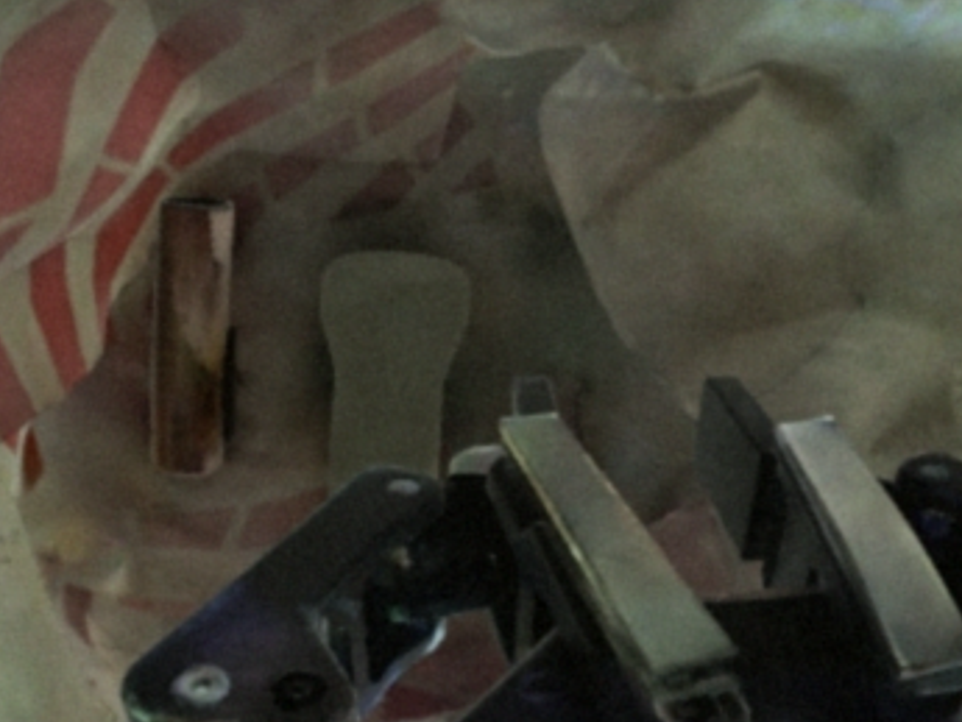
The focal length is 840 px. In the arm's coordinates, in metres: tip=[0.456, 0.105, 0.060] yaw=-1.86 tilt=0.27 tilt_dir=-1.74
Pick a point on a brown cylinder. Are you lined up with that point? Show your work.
Brown cylinder: at (185, 358)
Spot straight below the gripper: (451, 272)
Error right in the image ≈ -0.094 m
Error up in the image ≈ -0.018 m
Image right, in the arm's axes = (cos(yaw), sin(yaw)) = (cos(-1.86), sin(-1.86)) = (-0.285, -0.958)
Image up, in the arm's axes = (-sin(yaw), cos(yaw)) = (0.958, -0.285)
Move = error right · image right + error up · image up = -0.094 · (-0.285, -0.958) + (-0.018) · (0.958, -0.285) = (0.010, 0.095) m
New position = tip + move = (0.456, 0.105) + (0.010, 0.095) = (0.466, 0.200) m
Distance to move = √(0.010² + 0.095²) = 0.096 m
Lined up (within 0.02 m)? 0.096 ≥ 0.02, so no
